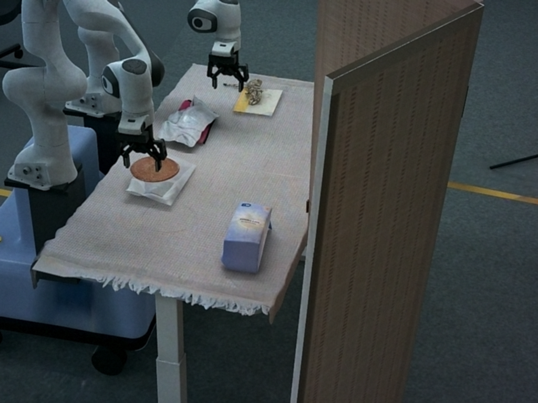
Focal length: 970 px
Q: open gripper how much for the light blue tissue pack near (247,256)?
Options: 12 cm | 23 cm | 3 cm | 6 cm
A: 12 cm
